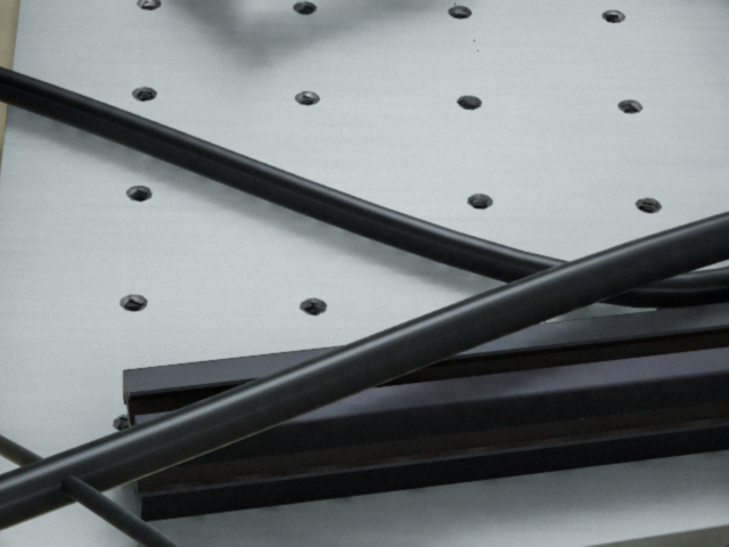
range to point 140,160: 65.1 cm
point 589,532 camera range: 56.1 cm
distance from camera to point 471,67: 68.8 cm
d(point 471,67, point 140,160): 9.2 cm
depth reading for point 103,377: 59.0 cm
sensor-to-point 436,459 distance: 56.3 cm
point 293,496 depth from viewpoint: 56.0 cm
